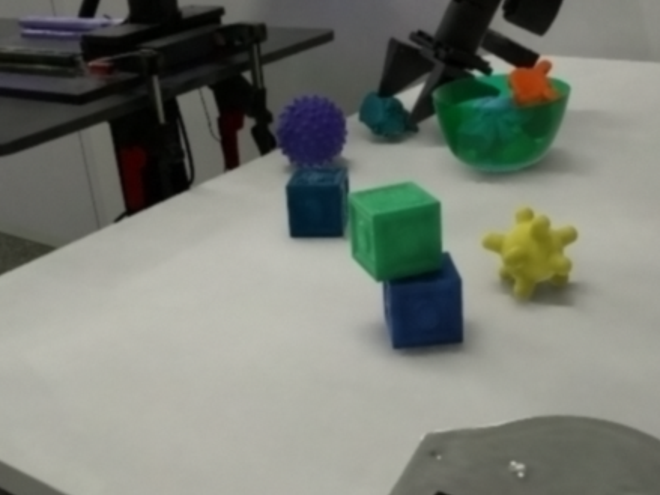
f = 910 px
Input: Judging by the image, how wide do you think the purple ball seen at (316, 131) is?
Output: 0.081 metres
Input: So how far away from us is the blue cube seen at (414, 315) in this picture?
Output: 0.681 metres
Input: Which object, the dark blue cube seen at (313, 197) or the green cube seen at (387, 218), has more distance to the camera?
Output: the dark blue cube
